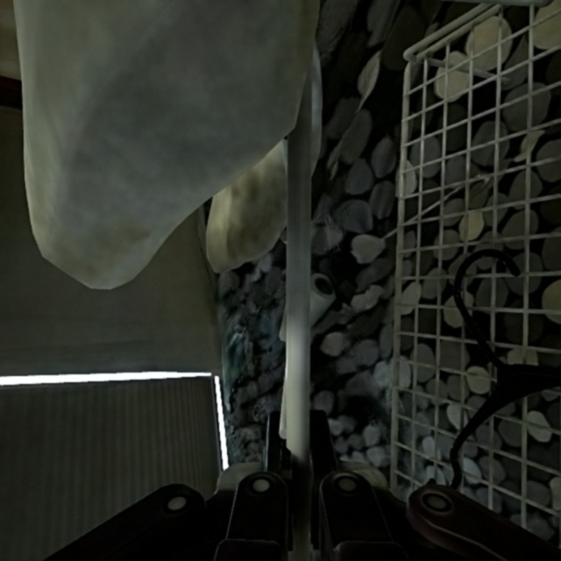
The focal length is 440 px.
the white wire rack located at column 496, row 77 alignment move from the gripper axis: Right by 7 inches and up by 7 inches
lateral gap from the jaws to the black coat hanger located at column 511, row 380: Right by 6 inches
axial distance tip to the white wire rack located at column 496, row 77: 10 inches
tool tip to the black coat hanger located at column 511, row 380 along axis: 7 inches
